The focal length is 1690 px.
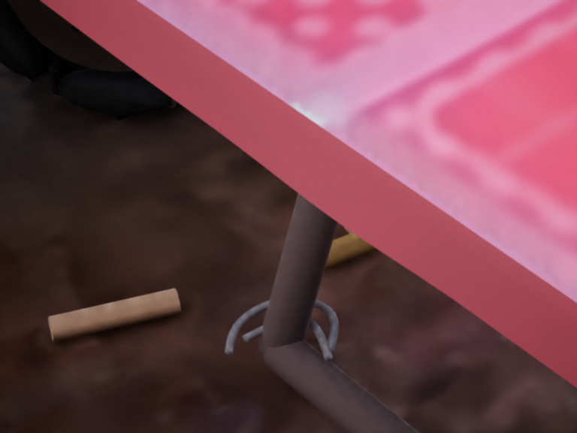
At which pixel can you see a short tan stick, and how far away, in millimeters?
(126, 316), 718 millimeters

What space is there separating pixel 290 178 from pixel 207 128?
50.1 cm

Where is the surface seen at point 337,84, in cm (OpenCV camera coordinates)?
(0.9, -2.5, 32.3)

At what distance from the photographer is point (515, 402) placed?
679 millimetres

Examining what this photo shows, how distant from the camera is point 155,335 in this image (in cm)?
71.7

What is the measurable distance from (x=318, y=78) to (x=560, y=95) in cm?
4.6

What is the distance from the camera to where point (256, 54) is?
33.3 centimetres

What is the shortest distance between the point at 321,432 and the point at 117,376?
0.091 metres

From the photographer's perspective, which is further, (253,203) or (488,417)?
(253,203)

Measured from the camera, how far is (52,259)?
758mm

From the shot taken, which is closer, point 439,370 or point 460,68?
point 460,68

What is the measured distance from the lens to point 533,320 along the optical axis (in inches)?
11.34

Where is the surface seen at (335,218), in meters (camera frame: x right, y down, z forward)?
(0.009, 0.000, 0.324)

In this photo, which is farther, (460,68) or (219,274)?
(219,274)

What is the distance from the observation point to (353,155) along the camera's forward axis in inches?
12.24

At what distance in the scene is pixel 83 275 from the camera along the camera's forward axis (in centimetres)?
74.9

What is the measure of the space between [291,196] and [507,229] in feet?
1.636

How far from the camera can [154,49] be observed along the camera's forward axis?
0.354 m
